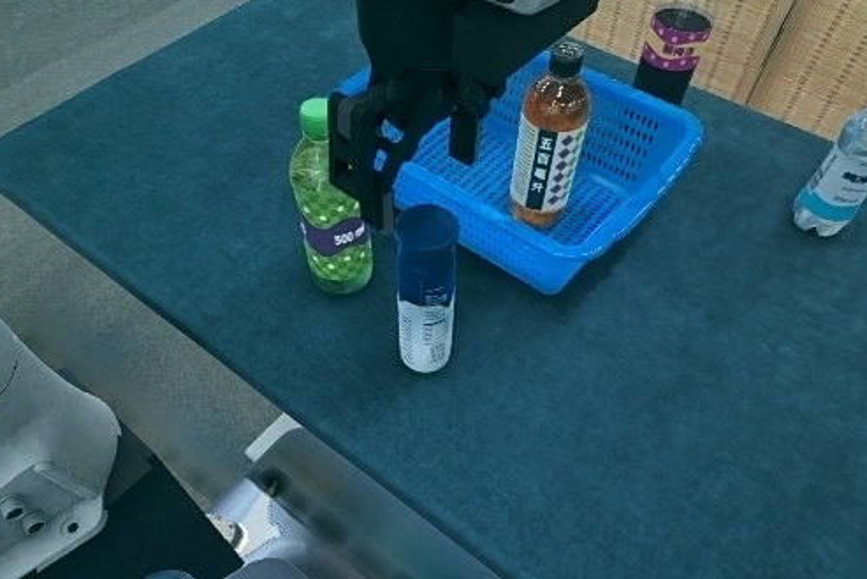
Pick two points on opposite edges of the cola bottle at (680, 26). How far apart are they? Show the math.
True size ≈ 6.3 cm
Edge pixels: (652, 15), (708, 37)
Apparent size = √((708 - 652)² + (37 - 15)²) = 60 px
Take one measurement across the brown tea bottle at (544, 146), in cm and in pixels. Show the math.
True size ≈ 6.2 cm
Edge pixels: (517, 141), (578, 153)
Apparent size = √((578 - 517)² + (153 - 141)²) = 62 px
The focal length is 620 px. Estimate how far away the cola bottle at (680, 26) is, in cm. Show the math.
Distance from the camera = focal length · true size / apparent size = 620 · 6.3 / 60 = 65.1 cm
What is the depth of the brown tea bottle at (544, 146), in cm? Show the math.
Distance from the camera = focal length · true size / apparent size = 620 · 6.2 / 62 = 62.0 cm
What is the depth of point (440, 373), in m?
0.591
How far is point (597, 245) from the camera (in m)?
0.551
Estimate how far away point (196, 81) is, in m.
0.857
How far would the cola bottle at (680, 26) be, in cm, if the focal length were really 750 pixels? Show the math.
Distance from the camera = focal length · true size / apparent size = 750 · 6.3 / 60 = 78.8 cm
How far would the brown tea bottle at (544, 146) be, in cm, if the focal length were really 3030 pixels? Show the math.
Distance from the camera = focal length · true size / apparent size = 3030 · 6.2 / 62 = 303.0 cm
